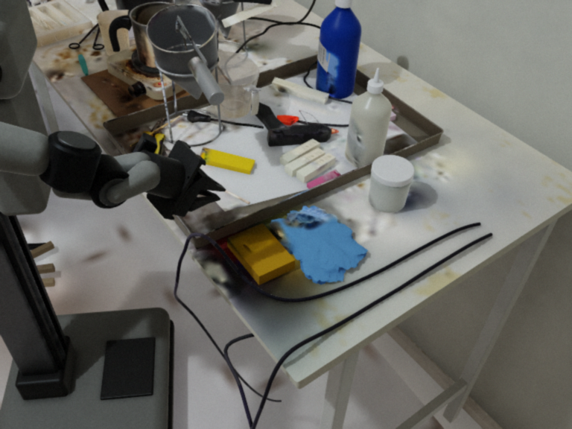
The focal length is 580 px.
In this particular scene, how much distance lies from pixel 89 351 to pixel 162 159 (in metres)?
1.19

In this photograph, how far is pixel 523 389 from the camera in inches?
64.34

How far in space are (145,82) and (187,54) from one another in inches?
11.63

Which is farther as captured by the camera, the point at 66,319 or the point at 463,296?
the point at 66,319

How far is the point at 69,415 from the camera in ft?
5.38

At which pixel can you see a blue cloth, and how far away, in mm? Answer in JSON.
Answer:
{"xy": [311, 240], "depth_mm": 1022}

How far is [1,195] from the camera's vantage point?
1.13 meters

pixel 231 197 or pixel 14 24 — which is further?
pixel 231 197

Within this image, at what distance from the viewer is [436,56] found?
1410 millimetres

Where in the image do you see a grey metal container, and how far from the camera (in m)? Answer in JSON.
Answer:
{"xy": [159, 31], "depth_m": 1.131}

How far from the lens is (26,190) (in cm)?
113.1

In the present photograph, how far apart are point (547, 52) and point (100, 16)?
3.397 ft

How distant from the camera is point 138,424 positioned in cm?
162.6

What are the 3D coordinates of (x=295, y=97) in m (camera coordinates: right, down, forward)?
(0.022, -0.273, 1.365)

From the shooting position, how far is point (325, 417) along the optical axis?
3.817 ft

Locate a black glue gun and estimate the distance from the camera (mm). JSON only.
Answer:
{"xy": [292, 136], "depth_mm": 1214}

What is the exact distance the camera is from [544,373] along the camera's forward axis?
153.9 centimetres

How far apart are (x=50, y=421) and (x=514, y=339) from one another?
130.2cm

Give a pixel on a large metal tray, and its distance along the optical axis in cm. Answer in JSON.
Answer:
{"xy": [220, 226], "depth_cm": 105.6}

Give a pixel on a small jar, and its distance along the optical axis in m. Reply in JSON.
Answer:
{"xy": [386, 182], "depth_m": 1.042}

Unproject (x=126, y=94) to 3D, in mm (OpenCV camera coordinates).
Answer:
(-371, -278, 1350)
